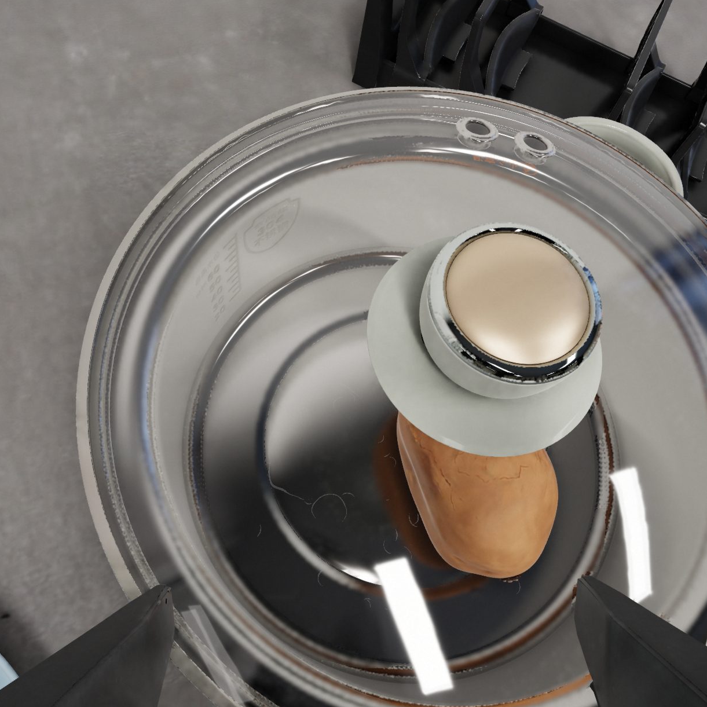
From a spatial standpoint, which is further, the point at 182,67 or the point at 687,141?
the point at 182,67

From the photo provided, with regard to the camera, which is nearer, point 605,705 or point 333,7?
point 605,705

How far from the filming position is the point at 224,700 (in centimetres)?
16.5

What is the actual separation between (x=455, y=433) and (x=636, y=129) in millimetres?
352

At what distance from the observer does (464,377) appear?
16.3 centimetres

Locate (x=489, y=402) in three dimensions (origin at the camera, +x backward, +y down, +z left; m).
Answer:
(-0.177, 0.013, -0.037)

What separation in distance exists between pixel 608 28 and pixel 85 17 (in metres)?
0.375

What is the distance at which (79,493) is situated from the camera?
1.028 feet

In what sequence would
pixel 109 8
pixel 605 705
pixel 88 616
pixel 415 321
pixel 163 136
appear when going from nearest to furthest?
1. pixel 605 705
2. pixel 415 321
3. pixel 88 616
4. pixel 163 136
5. pixel 109 8

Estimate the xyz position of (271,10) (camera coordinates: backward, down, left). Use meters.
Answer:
(-0.452, -0.239, 0.057)

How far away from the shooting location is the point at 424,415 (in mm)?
175

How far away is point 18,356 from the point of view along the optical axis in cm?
33.5

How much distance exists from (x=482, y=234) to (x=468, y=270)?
0.51 inches

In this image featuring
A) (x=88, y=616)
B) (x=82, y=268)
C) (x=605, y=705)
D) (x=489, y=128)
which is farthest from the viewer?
(x=82, y=268)

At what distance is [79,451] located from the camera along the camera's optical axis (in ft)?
0.609

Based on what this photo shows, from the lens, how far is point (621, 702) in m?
0.099

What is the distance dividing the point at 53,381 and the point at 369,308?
21.8 cm

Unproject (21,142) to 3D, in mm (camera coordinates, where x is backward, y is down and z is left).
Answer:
(-385, -126, 197)

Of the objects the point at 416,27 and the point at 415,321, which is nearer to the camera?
the point at 415,321

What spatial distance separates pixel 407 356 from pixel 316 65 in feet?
1.072

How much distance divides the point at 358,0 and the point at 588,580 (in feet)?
1.508

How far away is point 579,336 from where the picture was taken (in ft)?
0.528

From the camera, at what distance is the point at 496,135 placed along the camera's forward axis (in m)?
0.234
